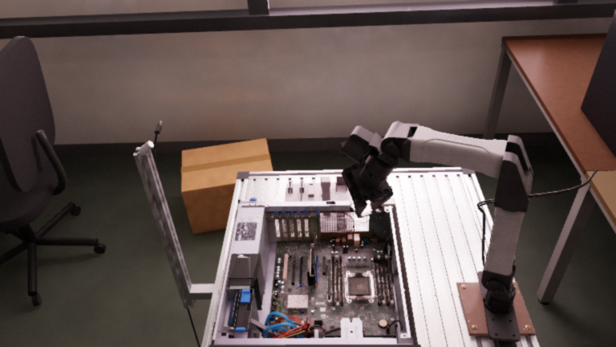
what's the real distance point (264, 198) to the disk drive caddy located at (241, 319)
No need to be exact.
2 ft.
Of the disk drive caddy located at (241, 319) and point (388, 107), which has the smaller depth?
The disk drive caddy located at (241, 319).
What's the additional depth of point (148, 320) compared with point (264, 198)? No need to be exact.
2 ft.
From this vantage point, how far off is point (275, 26)? No need to be exact.
8 ft.
Of the two, point (184, 61) and point (614, 287), which one is farther back?
Point (184, 61).
Determine whether point (545, 312) is positioned at a distance of less than 15 ft from the camera.
Yep.
What is the Euclidean distance between point (184, 61) and point (275, 26)? No need to be exact.
2 ft.
